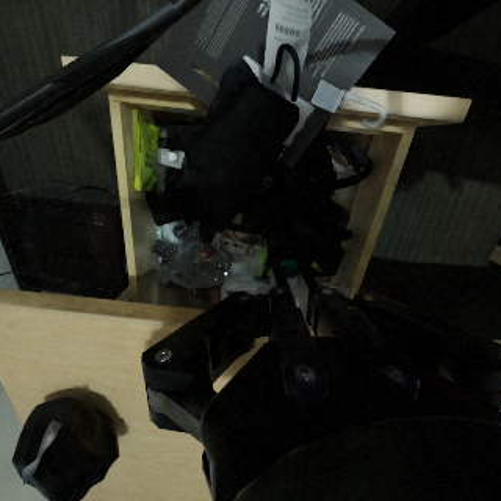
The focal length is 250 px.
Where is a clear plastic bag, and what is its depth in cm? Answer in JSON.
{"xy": [193, 270], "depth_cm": 38.6}
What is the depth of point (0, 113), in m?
0.071
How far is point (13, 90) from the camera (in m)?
0.847
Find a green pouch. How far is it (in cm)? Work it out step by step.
Pixel: (144, 163)
Endpoints: (146, 124), (146, 190)
Apparent size = 190 - 124 = 66 px
Physical size ≈ 8.4 cm
Distance from the camera = focal length * physical size / apparent size = 250 * 8.4 / 66 = 31.8 cm
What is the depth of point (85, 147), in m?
0.907
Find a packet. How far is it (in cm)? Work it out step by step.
Pixel: (235, 245)
Endpoints: (238, 278), (241, 232)
Apparent size = sqrt((241 - 238)^2 + (278 - 232)^2) = 46 px
Physical size ≈ 8.1 cm
Distance from the camera = focal length * physical size / apparent size = 250 * 8.1 / 46 = 44.0 cm
